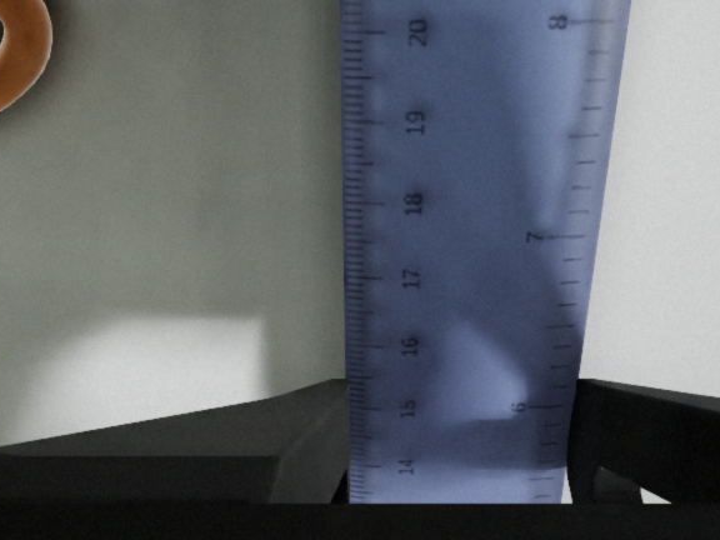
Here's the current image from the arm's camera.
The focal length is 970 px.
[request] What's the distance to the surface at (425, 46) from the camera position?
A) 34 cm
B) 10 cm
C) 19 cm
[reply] B) 10 cm
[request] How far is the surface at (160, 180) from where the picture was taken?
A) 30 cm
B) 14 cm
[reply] B) 14 cm
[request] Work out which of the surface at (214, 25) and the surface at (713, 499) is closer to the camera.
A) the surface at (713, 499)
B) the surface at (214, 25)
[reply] A) the surface at (713, 499)
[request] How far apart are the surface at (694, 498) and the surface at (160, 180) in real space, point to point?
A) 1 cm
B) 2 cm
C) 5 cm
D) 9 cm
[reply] D) 9 cm
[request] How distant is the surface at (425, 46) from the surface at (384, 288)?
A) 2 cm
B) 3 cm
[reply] B) 3 cm
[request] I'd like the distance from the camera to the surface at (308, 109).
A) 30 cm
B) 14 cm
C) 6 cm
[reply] B) 14 cm
